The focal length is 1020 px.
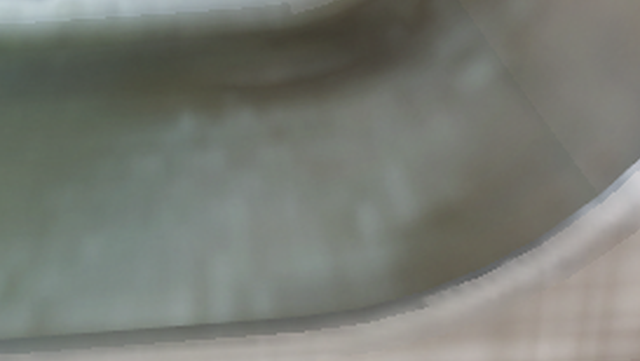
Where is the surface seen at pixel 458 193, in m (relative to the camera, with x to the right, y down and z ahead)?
(0.028, 0.003, 0.217)

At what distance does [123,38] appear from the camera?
1.052ft

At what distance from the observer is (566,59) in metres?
0.224

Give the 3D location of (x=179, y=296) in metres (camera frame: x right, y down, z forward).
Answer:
(-0.028, 0.023, 0.203)

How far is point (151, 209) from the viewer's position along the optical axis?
0.232 metres

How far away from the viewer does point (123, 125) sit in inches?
10.61

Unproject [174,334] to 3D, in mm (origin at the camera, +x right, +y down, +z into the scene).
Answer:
(-28, 29, 193)

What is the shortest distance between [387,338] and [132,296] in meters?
0.052

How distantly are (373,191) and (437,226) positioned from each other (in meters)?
0.024

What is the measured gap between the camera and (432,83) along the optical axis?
0.849 ft

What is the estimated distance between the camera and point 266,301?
20.1 centimetres

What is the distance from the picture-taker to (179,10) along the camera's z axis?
32.9 centimetres

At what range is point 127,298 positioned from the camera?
20.2 centimetres

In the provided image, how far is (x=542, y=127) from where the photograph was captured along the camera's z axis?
0.709ft
